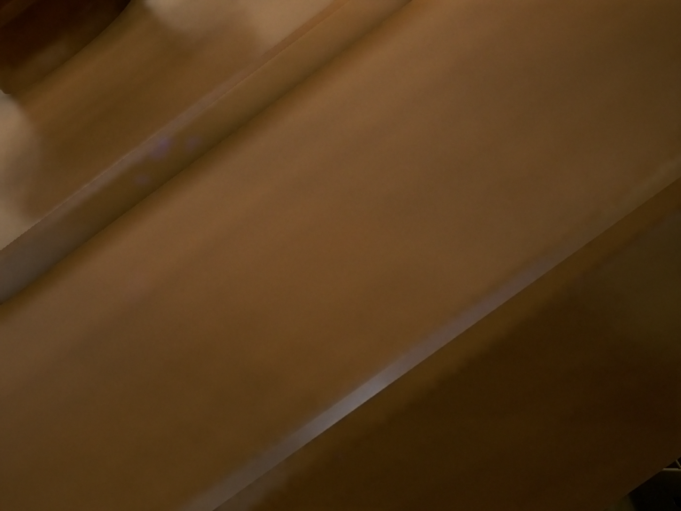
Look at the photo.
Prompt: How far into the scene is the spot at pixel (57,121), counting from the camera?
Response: 7 centimetres

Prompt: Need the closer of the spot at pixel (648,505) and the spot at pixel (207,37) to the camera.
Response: The spot at pixel (207,37)

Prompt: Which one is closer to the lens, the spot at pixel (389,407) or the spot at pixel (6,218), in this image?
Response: The spot at pixel (389,407)

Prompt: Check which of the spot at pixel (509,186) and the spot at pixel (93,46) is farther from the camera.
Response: The spot at pixel (93,46)

